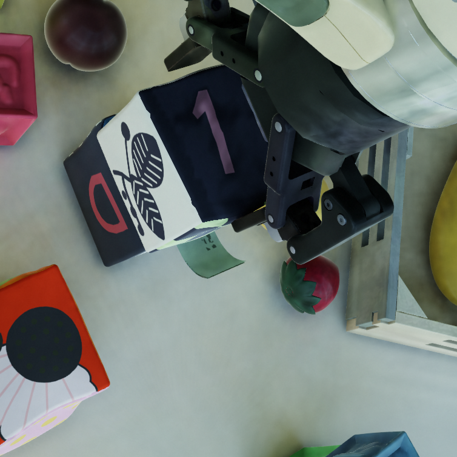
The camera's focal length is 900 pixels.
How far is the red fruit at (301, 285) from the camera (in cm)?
64.1
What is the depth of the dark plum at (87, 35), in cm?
57.5
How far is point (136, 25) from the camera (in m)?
0.65
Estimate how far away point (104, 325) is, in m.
0.59
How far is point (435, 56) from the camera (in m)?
0.29
